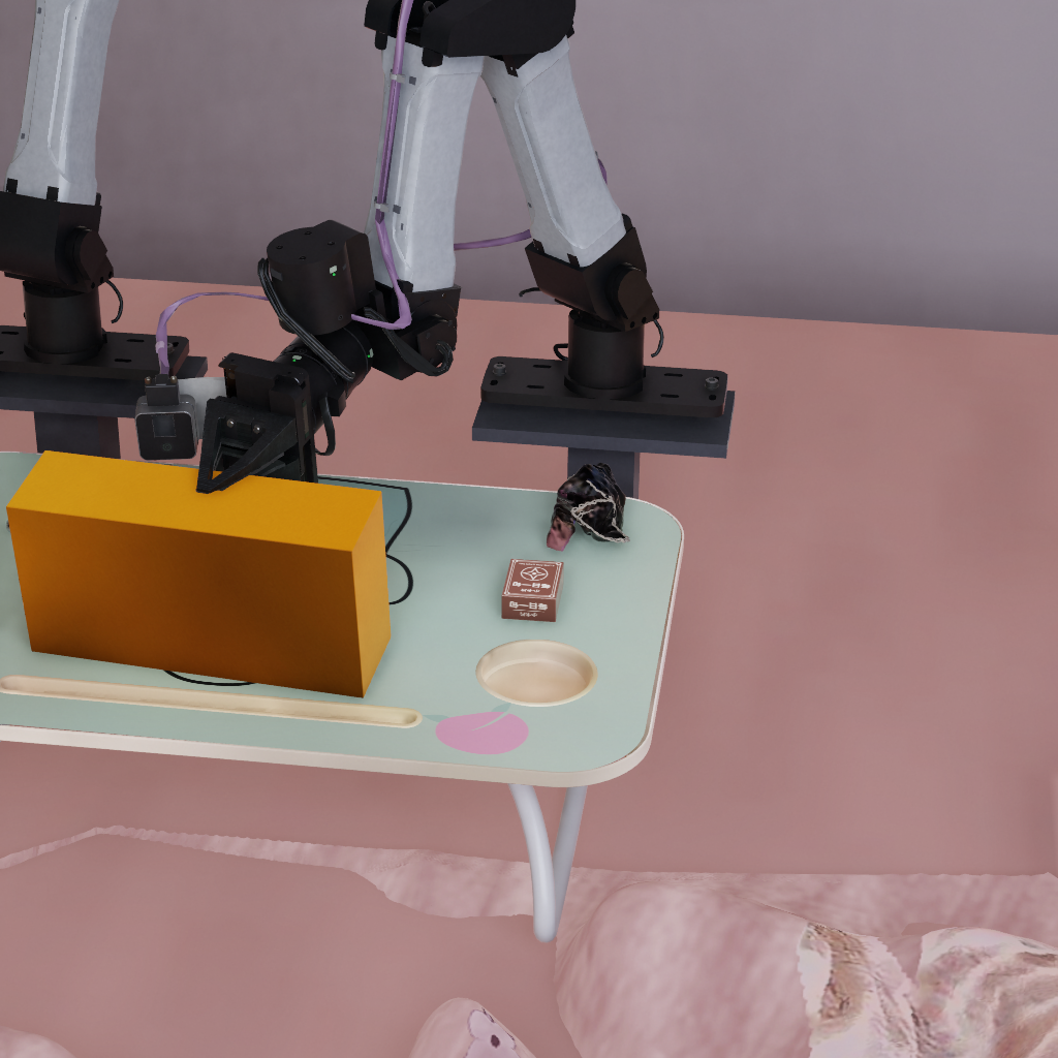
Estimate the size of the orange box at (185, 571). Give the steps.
Real span ≈ 25.9 cm
Edges: (13, 550), (388, 596)
Span in the image = sqrt((388 - 13)^2 + (596 - 550)^2) = 378 px
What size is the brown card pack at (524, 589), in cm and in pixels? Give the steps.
Real span ≈ 4.5 cm
Edges: (503, 588), (561, 592)
Span in the image = sqrt((561 - 503)^2 + (592 - 588)^2) = 58 px
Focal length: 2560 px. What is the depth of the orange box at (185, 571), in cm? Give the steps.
Distance = focal length * real span / span in the image = 2560 * 25.9 / 378 = 175.4 cm
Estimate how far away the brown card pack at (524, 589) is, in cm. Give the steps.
Distance = focal length * real span / span in the image = 2560 * 4.5 / 58 = 198.6 cm
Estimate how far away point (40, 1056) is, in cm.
157.6
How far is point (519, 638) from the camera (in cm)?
183.4
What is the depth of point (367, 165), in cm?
366.1
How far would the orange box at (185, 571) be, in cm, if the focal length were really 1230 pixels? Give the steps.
Distance = focal length * real span / span in the image = 1230 * 25.9 / 378 = 84.3 cm
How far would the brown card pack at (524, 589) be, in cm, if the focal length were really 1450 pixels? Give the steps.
Distance = focal length * real span / span in the image = 1450 * 4.5 / 58 = 112.5 cm
